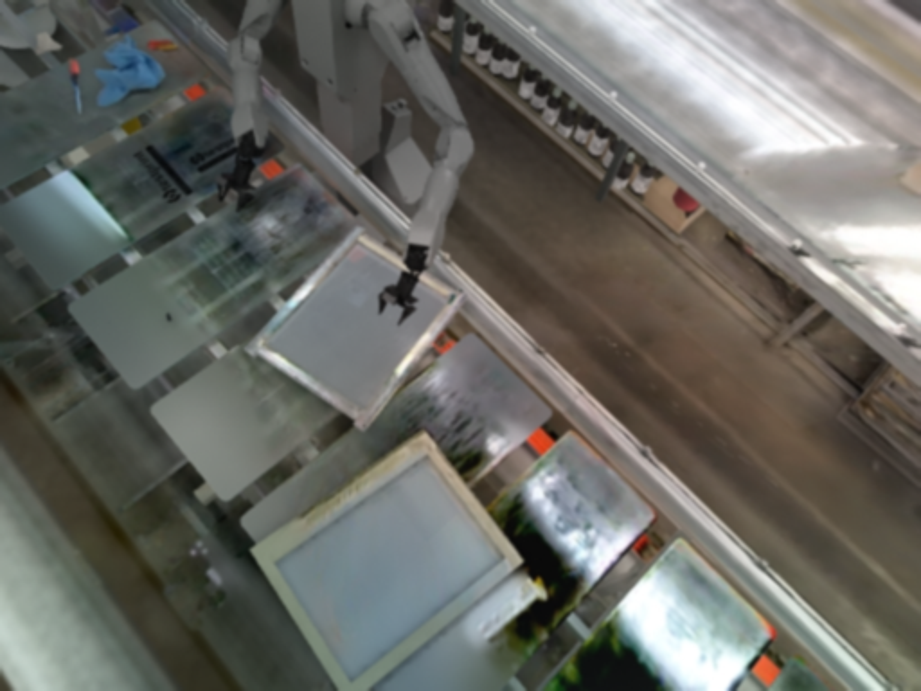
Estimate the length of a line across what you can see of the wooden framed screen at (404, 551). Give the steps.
True size: about 60.8 cm
Opposite edges: (298, 626), (478, 500)
Apparent size = sqrt((478 - 298)^2 + (626 - 500)^2) = 220 px
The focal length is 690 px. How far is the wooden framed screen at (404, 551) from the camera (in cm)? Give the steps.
Depth = focal length * true size / apparent size = 690 * 60.8 / 220 = 190.7 cm
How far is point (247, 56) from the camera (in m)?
2.437
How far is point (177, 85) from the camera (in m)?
2.674
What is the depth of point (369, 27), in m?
2.130
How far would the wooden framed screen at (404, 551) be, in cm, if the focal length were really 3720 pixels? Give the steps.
Depth = focal length * true size / apparent size = 3720 * 60.8 / 220 = 1028.1 cm
